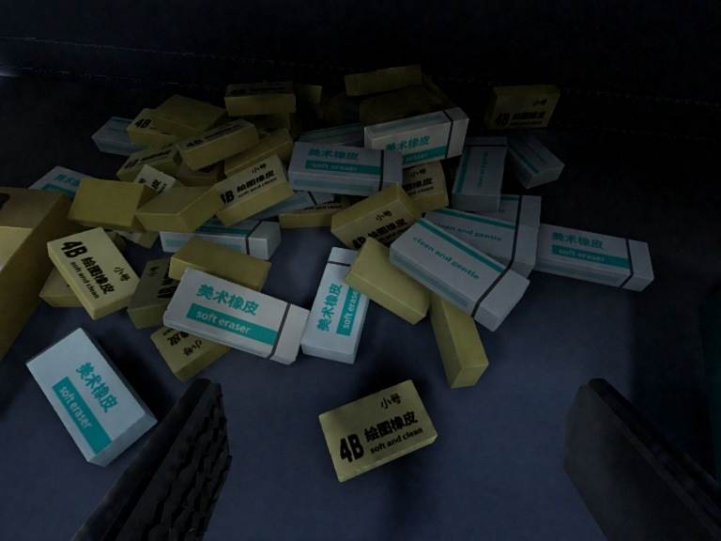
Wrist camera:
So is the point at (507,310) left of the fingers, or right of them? Right
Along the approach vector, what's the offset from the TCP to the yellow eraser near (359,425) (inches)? About 1.4 inches
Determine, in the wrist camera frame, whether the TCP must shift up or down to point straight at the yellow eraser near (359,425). Down
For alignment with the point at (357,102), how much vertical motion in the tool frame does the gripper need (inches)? 3.3 inches up
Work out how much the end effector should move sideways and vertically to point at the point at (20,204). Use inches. 6.6 inches left, 1.4 inches up
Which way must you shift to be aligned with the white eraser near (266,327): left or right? Left
